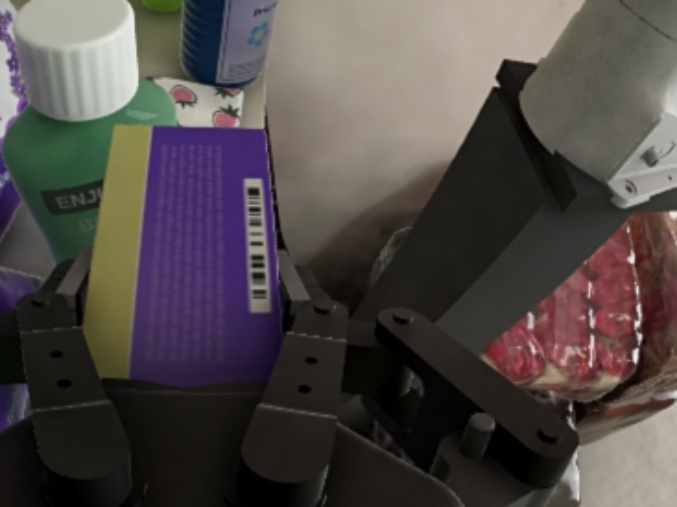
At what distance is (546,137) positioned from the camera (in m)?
0.42

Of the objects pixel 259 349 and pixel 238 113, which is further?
pixel 238 113

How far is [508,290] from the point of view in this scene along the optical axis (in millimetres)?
570

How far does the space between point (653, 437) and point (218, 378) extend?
1.82 m

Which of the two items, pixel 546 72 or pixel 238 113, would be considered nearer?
pixel 238 113

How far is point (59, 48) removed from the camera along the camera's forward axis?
0.419ft

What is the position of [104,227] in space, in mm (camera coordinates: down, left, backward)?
(-6, 63, -128)

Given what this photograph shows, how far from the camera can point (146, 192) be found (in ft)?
0.45

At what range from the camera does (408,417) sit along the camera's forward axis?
0.12 m

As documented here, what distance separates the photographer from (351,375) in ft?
0.40

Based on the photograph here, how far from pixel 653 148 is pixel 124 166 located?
0.43 metres

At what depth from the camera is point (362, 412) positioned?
1002 mm

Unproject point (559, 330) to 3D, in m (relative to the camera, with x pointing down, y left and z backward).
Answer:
(0.139, -0.372, -0.802)

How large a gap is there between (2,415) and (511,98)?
48.2 centimetres

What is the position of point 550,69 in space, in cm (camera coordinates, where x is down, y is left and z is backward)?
(-15.0, -19.8, -41.3)

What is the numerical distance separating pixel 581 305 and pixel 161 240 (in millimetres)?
836

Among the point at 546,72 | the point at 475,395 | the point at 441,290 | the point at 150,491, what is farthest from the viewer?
the point at 441,290

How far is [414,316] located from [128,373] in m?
0.07

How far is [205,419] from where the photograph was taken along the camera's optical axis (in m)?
0.08

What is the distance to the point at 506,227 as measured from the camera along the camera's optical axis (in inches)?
18.84

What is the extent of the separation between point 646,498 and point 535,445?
1.75 metres

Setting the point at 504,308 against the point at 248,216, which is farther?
the point at 504,308

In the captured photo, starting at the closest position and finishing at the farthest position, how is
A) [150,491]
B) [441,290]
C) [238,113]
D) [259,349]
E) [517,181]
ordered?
[150,491] → [259,349] → [238,113] → [517,181] → [441,290]
